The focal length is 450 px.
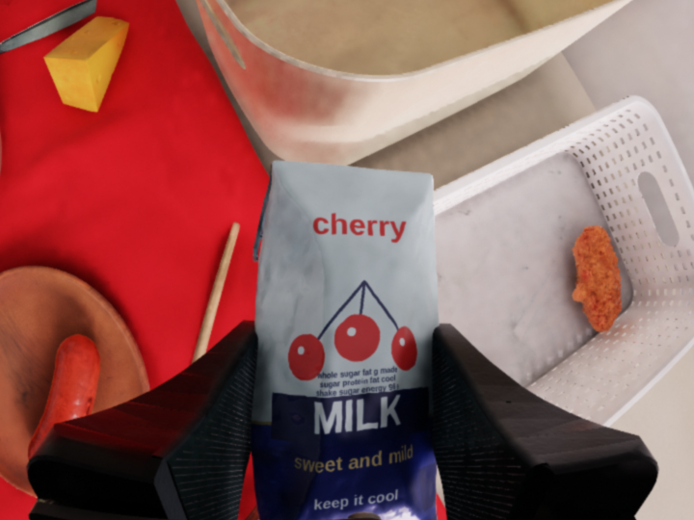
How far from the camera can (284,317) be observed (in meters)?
0.105

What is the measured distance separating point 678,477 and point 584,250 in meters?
0.250

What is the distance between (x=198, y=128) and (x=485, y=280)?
201 millimetres

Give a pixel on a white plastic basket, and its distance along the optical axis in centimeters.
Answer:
(530, 244), 28.7 centimeters

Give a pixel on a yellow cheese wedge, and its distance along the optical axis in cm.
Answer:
(99, 46), 22.1 cm

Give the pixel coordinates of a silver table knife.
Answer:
(77, 12)

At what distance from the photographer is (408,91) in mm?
149

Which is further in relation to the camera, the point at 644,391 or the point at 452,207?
the point at 452,207

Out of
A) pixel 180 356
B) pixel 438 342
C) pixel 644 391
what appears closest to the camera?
pixel 438 342

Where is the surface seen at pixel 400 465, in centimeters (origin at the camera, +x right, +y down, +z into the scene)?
(1.2, 4.7, 9.5)

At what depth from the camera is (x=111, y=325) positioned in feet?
0.767

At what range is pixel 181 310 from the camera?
0.813ft

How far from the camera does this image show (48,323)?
0.754 ft

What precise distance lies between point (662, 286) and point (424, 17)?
0.261m

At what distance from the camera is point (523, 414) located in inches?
2.83

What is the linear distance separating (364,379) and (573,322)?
24.6 centimetres

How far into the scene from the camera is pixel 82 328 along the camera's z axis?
0.233 meters

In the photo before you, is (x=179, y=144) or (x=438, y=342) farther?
(x=179, y=144)

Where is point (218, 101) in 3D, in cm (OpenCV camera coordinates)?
(-7.6, -9.3, 24.6)

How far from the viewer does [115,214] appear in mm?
247
